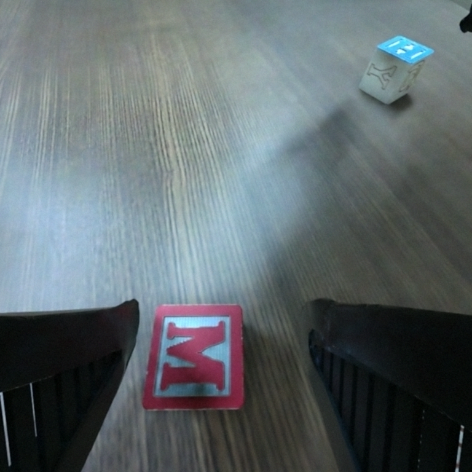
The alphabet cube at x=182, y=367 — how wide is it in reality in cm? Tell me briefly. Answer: About 3.0 centimeters, judging by the image.
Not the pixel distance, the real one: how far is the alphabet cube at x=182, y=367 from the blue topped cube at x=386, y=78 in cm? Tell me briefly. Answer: ~23.3 centimeters
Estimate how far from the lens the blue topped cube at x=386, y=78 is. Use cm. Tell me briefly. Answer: The camera is 17.8 centimeters from the blue topped cube at x=386, y=78.
